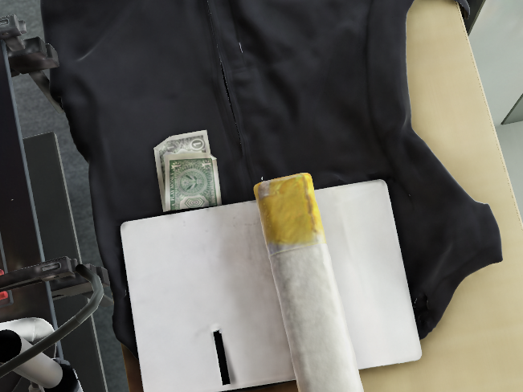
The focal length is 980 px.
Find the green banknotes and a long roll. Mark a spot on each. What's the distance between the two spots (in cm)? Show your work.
Green banknotes: at (175, 157), depth ~ 109.5 cm
Long roll: at (301, 228), depth ~ 101.1 cm
Difference in the image plane ~ 15.3 cm
Depth difference = 109.5 - 101.1 = 8.4 cm
Distance = sqrt(difference in the image plane**2 + depth difference**2) = sqrt(15.3**2 + 8.4**2) = 17.5 cm
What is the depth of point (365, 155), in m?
1.090
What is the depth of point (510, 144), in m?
1.796
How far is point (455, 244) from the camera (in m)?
1.021
